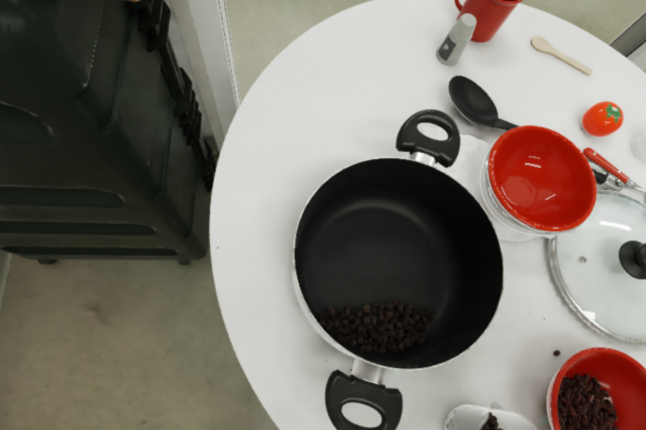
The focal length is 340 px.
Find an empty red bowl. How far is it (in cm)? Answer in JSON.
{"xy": [545, 172], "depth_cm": 53.0}
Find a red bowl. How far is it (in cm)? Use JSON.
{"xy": [645, 424], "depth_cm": 43.9}
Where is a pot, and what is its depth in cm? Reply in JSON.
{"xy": [400, 247], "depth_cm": 49.0}
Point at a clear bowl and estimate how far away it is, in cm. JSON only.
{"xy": [519, 228], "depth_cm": 46.9}
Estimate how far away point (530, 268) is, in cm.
51.4
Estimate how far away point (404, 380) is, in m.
0.446
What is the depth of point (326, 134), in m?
0.525
